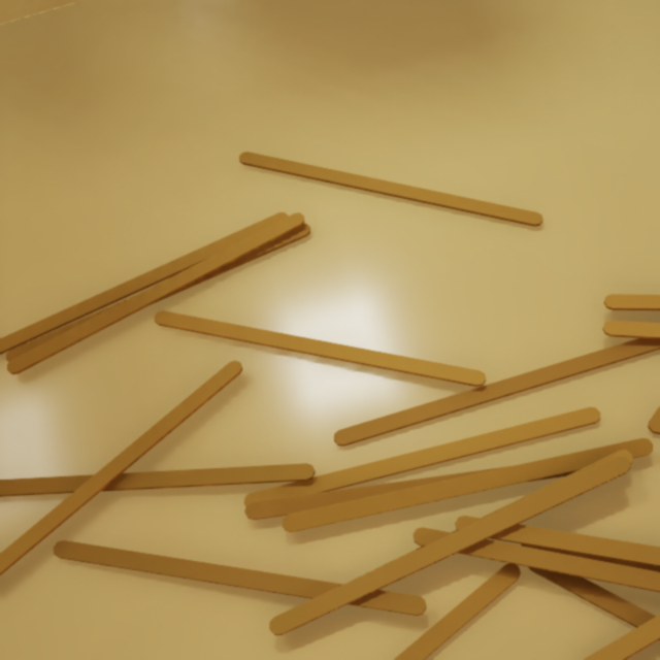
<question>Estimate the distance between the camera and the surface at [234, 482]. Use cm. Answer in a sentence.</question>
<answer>I'd estimate 26.3 cm.</answer>
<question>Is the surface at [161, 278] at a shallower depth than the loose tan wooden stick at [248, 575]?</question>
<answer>no</answer>
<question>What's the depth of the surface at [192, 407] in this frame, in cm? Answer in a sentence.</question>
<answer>The depth is 27.3 cm.</answer>
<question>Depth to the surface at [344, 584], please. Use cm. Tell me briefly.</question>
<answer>24.3 cm or so.</answer>
